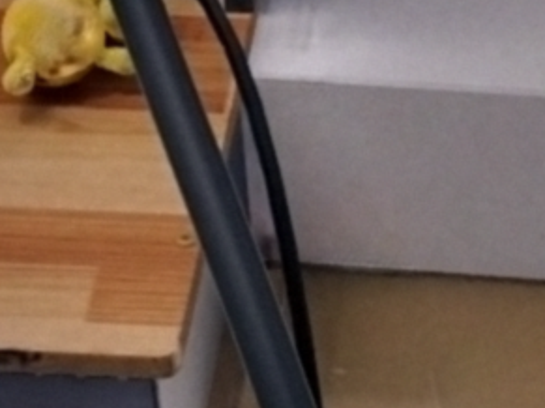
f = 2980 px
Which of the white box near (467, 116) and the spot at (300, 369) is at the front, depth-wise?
the spot at (300, 369)

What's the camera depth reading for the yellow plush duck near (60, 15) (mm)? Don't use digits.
one thousand one hundred sixty-seven millimetres

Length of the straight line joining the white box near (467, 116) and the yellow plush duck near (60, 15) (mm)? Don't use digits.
one hundred seventy-two millimetres

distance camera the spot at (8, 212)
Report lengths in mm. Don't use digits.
one thousand one hundred thirty-six millimetres

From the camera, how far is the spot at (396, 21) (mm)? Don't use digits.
one thousand two hundred thirty-seven millimetres

